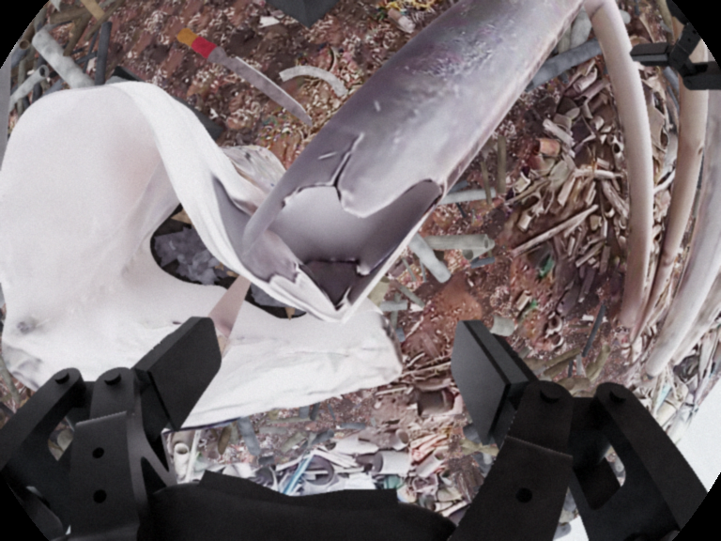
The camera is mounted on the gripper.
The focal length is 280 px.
The grey broken pipe at pixel <391, 176> lies at a distance from the white curved pipe bend at pixel <335, 81> of about 44.3 centimeters.
The front-to-back separation from the grey broken pipe at pixel <391, 176> back to the long beige pipe at pixel <637, 230> is 29.8 centimeters.
The camera depth at the knife at pixel <264, 83> is 46.8 centimeters.
Of the white curved pipe bend at pixel <335, 81> and the spot at <313, 411>, the shallower in depth is the white curved pipe bend at pixel <335, 81>.
The distance between the lens and the spot at <46, 221> is 9.1 centimeters.
The 3D distance between the knife at pixel <264, 83> and the long beige pipe at pixel <637, 230> comes to 94.0 centimeters.
The estimated depth of the spot at <242, 487> from the camera is 3.2 centimeters.
